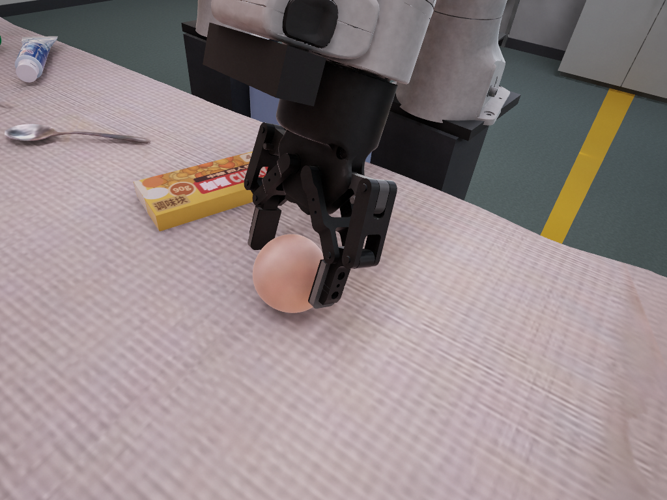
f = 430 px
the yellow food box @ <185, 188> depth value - 17.9 inches.
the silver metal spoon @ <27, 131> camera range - 21.6 inches.
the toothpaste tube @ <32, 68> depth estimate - 25.4 inches.
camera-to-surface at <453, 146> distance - 25.6 inches.
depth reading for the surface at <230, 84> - 35.4 inches.
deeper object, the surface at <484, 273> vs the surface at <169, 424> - The surface at <484, 273>.
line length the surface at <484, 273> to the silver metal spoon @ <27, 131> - 22.6 inches.
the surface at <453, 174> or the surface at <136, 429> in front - The surface at <136, 429>.
